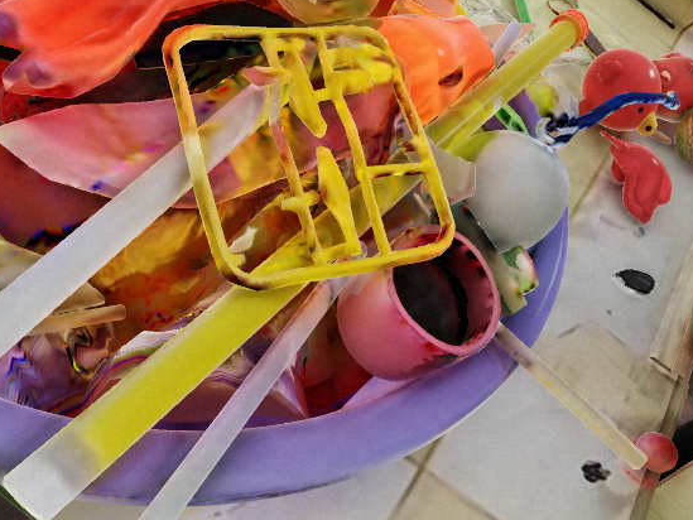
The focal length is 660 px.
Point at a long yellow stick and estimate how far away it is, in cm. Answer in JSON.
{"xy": [90, 453], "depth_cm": 16.8}
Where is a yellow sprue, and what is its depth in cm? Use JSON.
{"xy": [301, 95], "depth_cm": 22.8}
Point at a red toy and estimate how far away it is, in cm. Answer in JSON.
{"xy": [654, 179], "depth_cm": 49.4}
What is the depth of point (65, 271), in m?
0.19
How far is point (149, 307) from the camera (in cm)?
23.9
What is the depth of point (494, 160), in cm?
27.6
